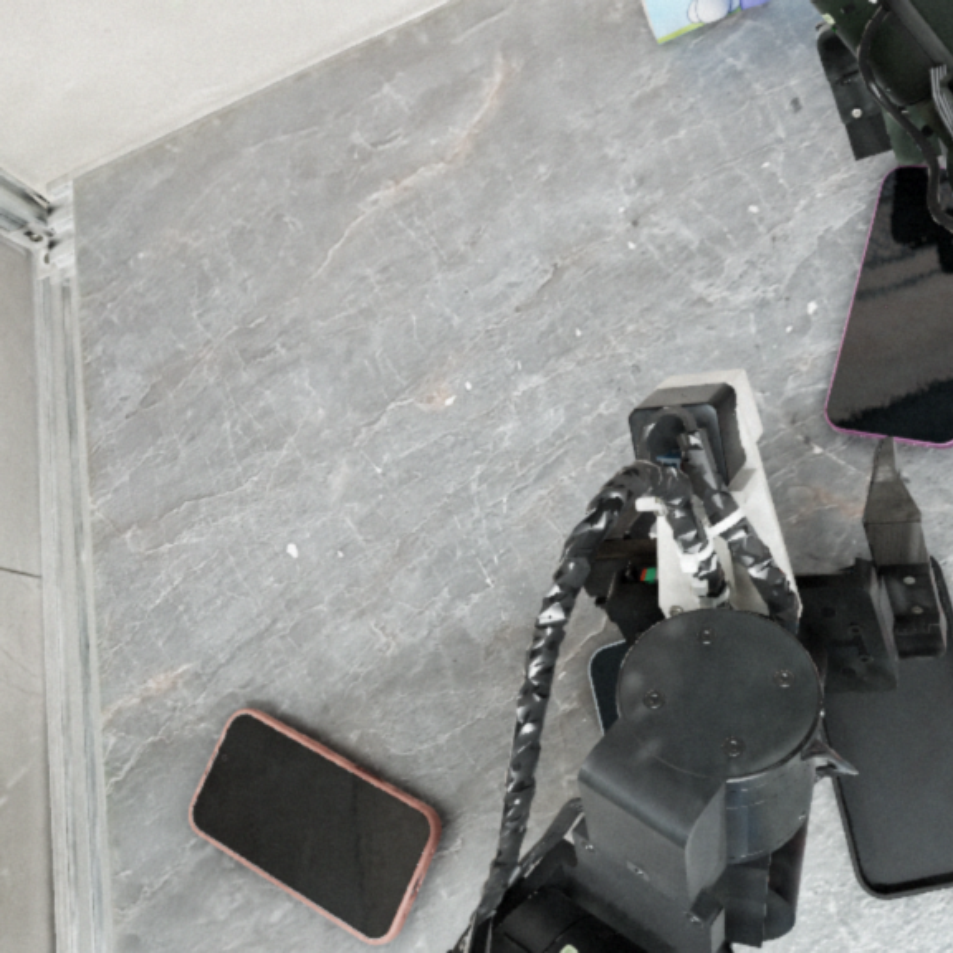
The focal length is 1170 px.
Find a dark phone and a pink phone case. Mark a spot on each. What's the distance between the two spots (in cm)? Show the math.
Dark phone: at (301, 806), depth: about 64.0 cm
Pink phone case: at (427, 856), depth: about 60.9 cm
Offset across the image: about 7.6 cm
Depth offset = 64.0 - 60.9 = 3.1 cm
Distance = sqrt(offset across the image^2 + depth offset^2) = sqrt(7.6^2 + 3.1^2) = 8.2 cm
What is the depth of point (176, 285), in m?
0.79
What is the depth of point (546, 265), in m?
0.69
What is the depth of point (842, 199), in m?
0.63
